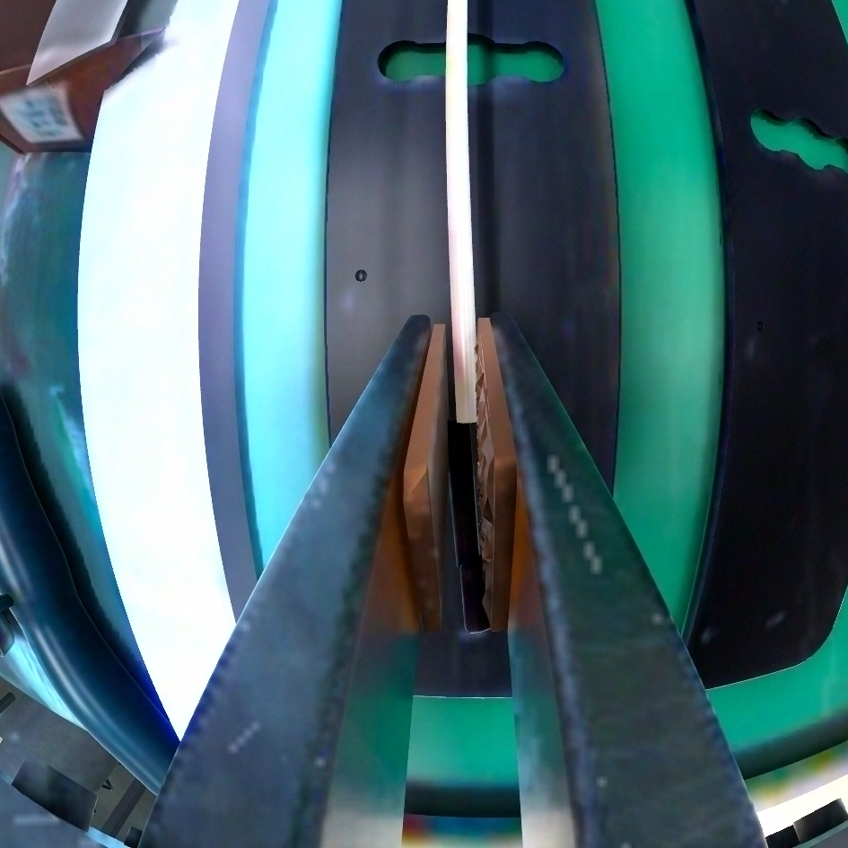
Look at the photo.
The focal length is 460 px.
From the hand's current position, the black plate at (801, 307) is to the right.
To face the black plate at (801, 307) head-on, the arm should shift in its camera frame up.
The camera sees the black plate at (801, 307) at a depth of 4 inches.
